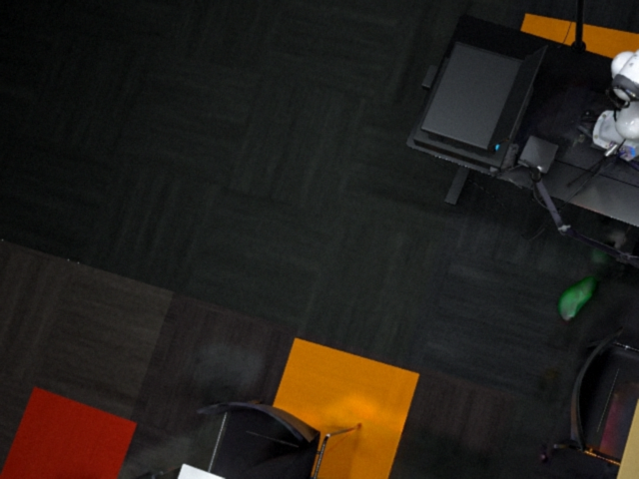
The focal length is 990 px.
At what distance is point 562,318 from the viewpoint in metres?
4.387

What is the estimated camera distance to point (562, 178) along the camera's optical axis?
3.751 meters

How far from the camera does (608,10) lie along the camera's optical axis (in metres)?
4.691

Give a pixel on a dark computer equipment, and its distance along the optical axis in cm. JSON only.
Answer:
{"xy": [496, 88], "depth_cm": 371.9}

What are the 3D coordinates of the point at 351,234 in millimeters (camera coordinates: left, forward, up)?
(-156, 4730, 26)

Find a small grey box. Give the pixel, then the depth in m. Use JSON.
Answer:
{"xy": [535, 146], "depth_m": 3.757}

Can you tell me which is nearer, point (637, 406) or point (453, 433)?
point (637, 406)

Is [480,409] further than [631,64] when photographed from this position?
Yes

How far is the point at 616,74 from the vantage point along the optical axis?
3.066m

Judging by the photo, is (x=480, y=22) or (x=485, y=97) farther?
(x=480, y=22)

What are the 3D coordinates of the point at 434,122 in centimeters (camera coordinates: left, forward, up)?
(-43.8, 374.3, 44.6)

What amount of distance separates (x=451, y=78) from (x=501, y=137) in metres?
0.372

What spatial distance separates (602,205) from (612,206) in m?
0.036

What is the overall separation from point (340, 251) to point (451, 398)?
870 mm

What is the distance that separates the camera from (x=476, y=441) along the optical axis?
172.01 inches

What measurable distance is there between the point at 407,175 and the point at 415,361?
0.897 meters

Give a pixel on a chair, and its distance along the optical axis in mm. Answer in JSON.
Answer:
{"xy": [302, 447], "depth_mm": 4089}

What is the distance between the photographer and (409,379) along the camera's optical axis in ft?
14.770

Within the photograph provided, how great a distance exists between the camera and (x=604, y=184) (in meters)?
3.709

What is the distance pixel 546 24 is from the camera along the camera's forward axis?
4.747m
